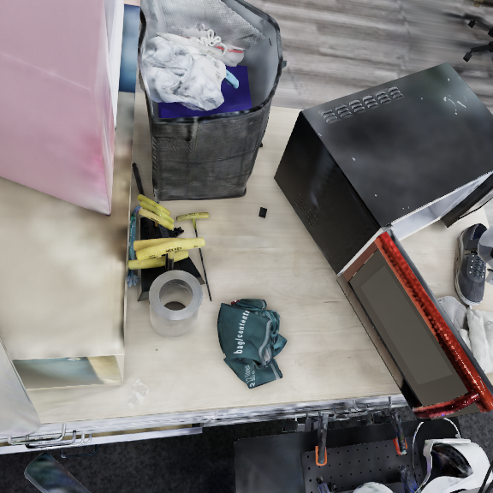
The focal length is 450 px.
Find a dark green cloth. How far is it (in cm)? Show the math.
Location: (238, 329)
Opposite edges: (242, 298), (264, 384)
Size in pixels = √((264 - 242)² + (384 - 298)²) = 89 px
Actual size ≈ 19.6 cm
Depth = focal length · actual size / size in pixels = 450 · 19.6 / 89 = 99.1 cm
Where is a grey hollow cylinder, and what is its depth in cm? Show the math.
Location: (179, 287)
Opposite edges: (149, 303), (200, 303)
Size in pixels = 200 - 149 = 51 px
Actual size ≈ 9.6 cm
Depth = focal length · actual size / size in pixels = 450 · 9.6 / 51 = 84.7 cm
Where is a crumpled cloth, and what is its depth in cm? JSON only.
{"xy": [166, 71], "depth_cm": 90.5}
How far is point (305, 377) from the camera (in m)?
1.033
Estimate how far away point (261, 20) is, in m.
1.036
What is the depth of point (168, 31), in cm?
108.8
